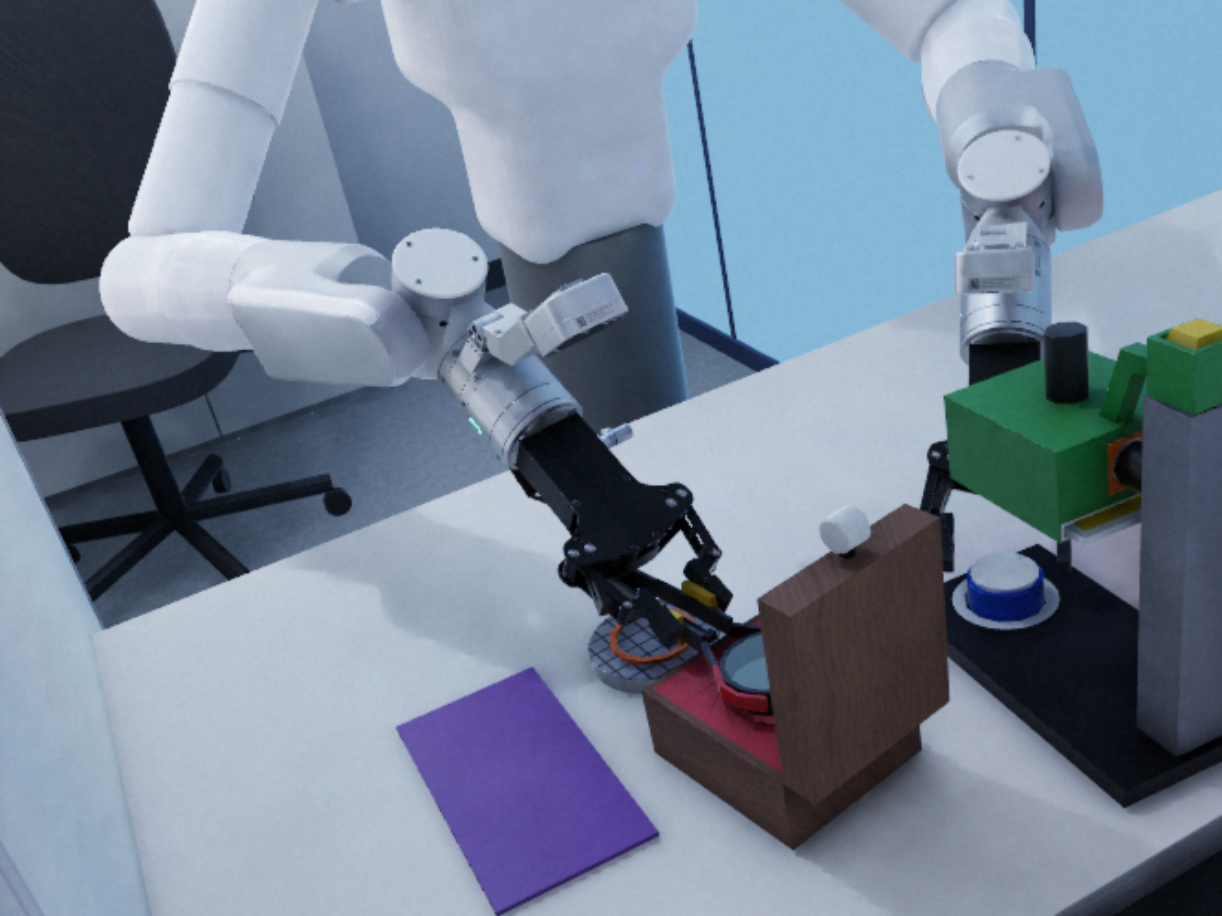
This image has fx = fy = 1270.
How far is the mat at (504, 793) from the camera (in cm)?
71.9
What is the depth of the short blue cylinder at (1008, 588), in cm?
71.9
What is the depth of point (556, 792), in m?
0.707
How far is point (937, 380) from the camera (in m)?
1.058
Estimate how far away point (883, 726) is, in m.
0.617
